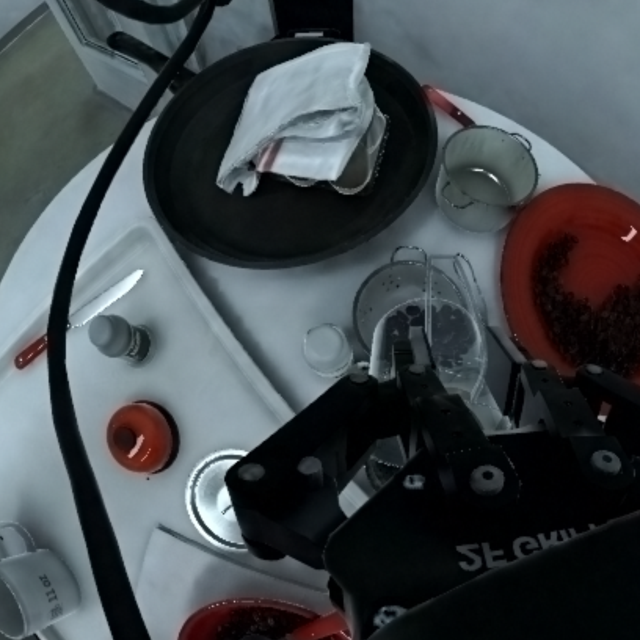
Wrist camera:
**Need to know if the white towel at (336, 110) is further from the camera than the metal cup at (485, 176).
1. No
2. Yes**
1.

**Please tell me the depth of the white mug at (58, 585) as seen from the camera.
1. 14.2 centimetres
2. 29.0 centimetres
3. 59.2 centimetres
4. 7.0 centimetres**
2.

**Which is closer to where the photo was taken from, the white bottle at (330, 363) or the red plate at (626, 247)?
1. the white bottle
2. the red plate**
1.

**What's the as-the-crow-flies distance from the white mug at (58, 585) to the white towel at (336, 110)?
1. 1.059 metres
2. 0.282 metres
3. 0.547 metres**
3.

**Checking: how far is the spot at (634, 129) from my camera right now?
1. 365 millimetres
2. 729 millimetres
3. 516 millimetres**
1.

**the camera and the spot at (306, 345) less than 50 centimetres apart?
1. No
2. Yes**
2.

